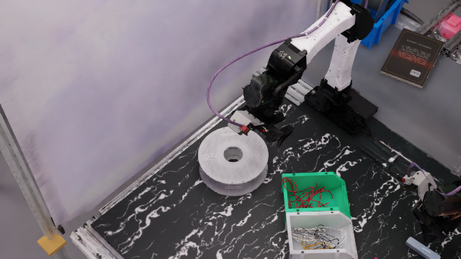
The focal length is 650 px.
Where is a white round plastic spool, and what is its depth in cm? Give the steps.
Position in the image: (248, 163)
Endpoints: (198, 161), (267, 161)
Size in the image = 267 − 198 = 69 px
Actual size ≈ 19.4 cm
Distance = focal length × actual size ÷ size in the image = 650 × 19.4 ÷ 69 = 182.8 cm
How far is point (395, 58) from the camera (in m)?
2.115
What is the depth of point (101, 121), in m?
1.674
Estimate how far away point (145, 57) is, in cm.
162.7
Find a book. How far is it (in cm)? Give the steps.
Position in the image: (415, 65)
Endpoints: (392, 47), (432, 67)
Size in the image = √((432 − 392)² + (67 − 47)²) = 45 px
Actual size ≈ 14.6 cm
Distance = focal length × actual size ÷ size in the image = 650 × 14.6 ÷ 45 = 210.9 cm
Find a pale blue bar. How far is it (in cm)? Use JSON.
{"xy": [429, 252], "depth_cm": 169.6}
